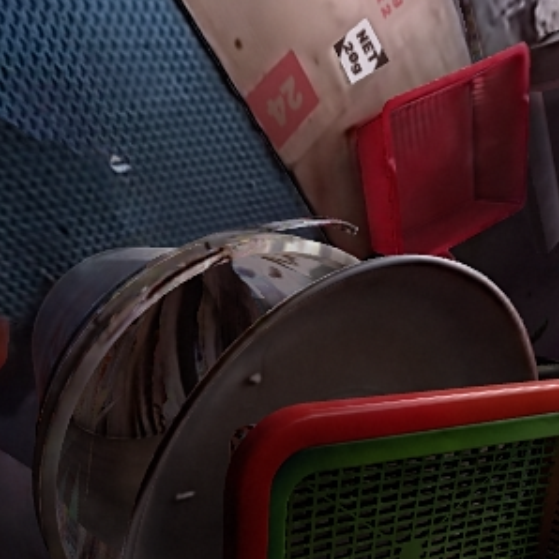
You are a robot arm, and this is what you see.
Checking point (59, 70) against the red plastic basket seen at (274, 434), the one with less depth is the red plastic basket seen at (274, 434).
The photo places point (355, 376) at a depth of 13.5 inches.
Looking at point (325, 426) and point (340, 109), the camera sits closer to point (325, 426).
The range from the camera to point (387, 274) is 12.0 inches.
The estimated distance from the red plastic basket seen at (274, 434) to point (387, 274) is 7.8 inches.
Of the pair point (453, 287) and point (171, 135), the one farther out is point (171, 135).
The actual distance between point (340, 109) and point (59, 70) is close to 14.5 inches.
